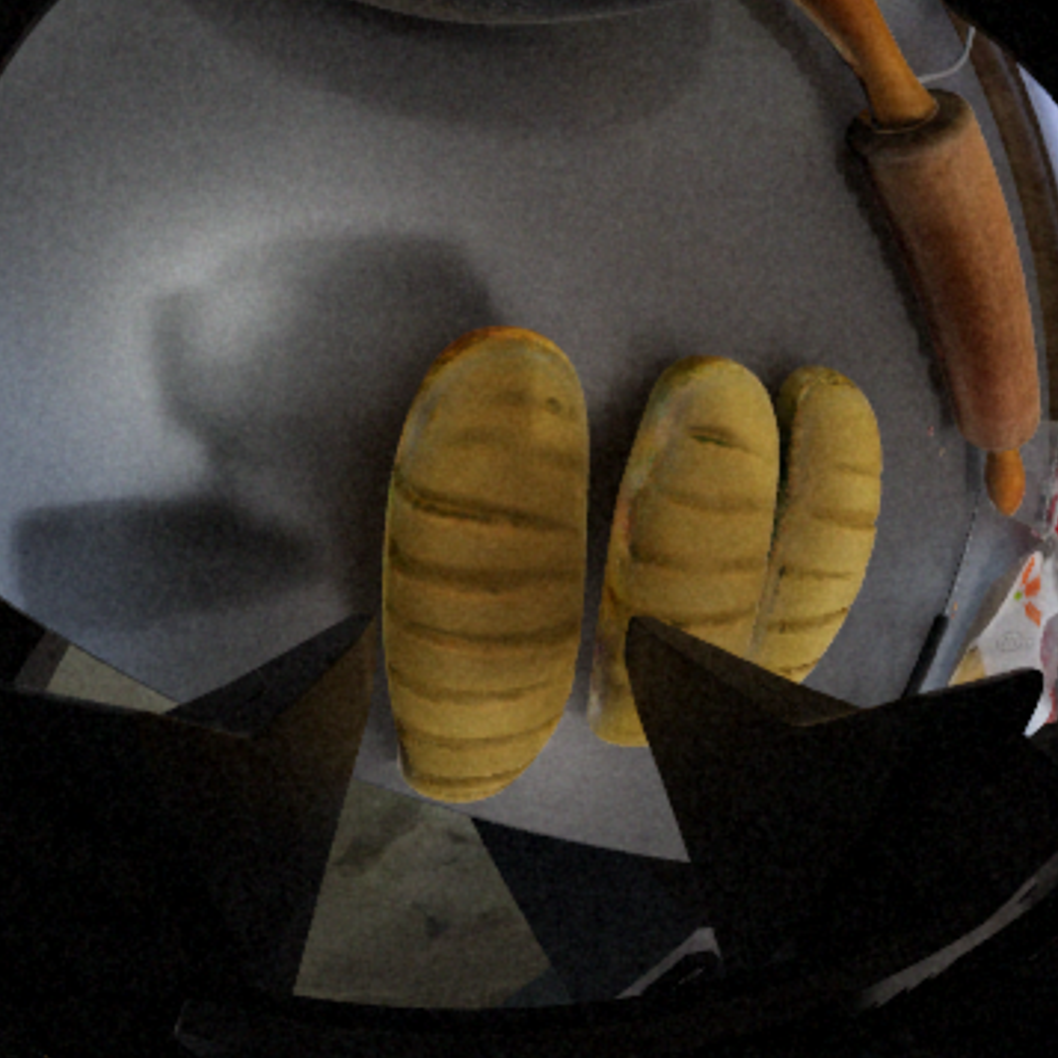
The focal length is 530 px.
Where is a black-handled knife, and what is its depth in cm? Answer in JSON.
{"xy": [932, 641], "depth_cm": 30.1}
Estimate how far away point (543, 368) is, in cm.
9.8
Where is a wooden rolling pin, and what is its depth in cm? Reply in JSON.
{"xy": [994, 398], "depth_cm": 17.1}
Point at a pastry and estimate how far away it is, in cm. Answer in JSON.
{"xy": [463, 505], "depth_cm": 9.8}
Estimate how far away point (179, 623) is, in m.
0.115
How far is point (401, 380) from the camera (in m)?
0.117
